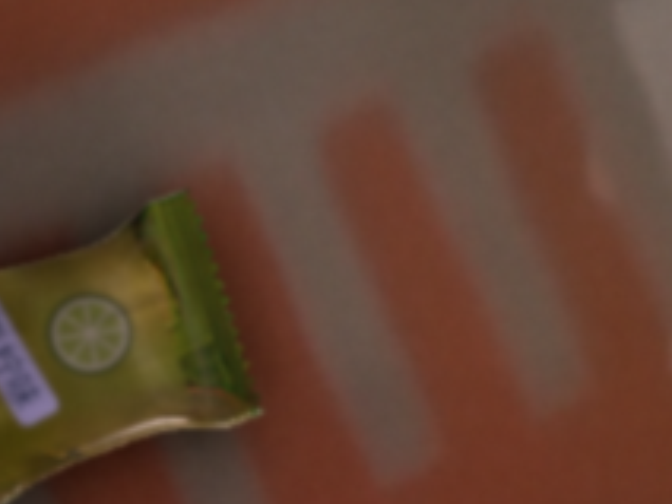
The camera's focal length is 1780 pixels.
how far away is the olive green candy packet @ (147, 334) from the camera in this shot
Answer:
0.233 m.
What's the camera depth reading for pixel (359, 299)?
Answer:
0.244 m.
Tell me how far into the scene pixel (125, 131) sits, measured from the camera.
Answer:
0.243 m.
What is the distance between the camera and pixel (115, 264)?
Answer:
0.234 m.
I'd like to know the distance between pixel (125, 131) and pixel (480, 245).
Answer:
0.051 m.
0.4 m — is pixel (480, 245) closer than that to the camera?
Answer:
Yes.
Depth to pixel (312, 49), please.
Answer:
0.244 m.
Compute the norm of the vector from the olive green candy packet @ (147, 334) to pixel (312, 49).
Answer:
0.045 m.
